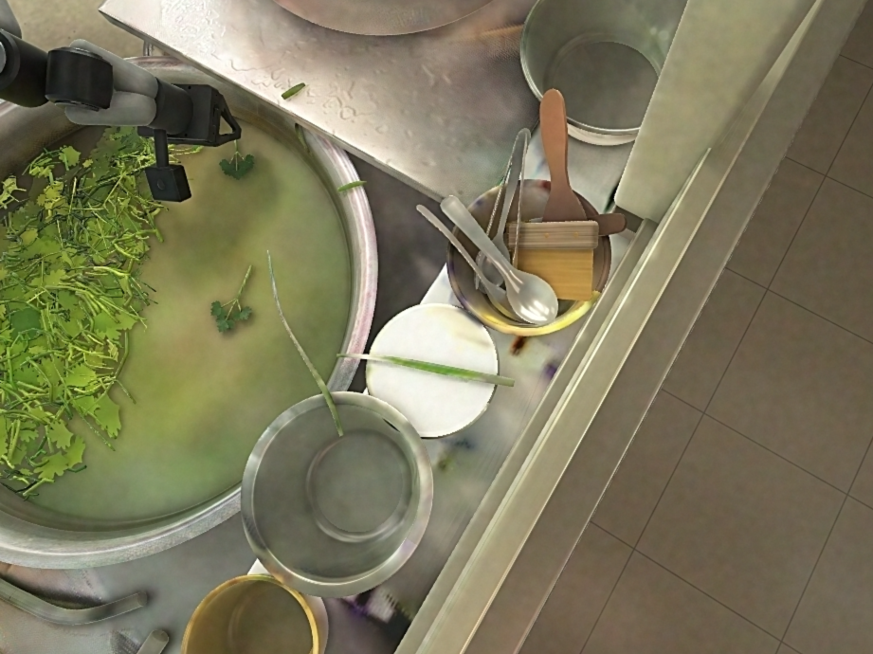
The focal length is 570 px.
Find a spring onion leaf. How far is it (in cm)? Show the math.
Location: (478, 375)
Opposite edges: (348, 353), (514, 382)
Size in the image = sqrt((514 - 348)^2 + (382 - 353)^2) = 169 px
True size: about 17.5 cm
Distance = focal length * true size / size in the image = 570 * 17.5 / 169 = 59.0 cm
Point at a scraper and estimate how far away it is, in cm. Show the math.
Location: (572, 276)
Opposite edges: (554, 291), (559, 221)
Size in the image = sqrt((559 - 554)^2 + (291 - 221)^2) = 70 px
True size: about 7.3 cm
Distance = focal length * true size / size in the image = 570 * 7.3 / 70 = 59.4 cm
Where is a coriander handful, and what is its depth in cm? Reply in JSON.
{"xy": [23, 318], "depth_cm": 76.1}
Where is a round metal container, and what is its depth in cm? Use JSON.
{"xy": [315, 489], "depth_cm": 61.4}
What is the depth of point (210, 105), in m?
0.68
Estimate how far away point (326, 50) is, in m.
0.73
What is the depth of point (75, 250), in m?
0.78
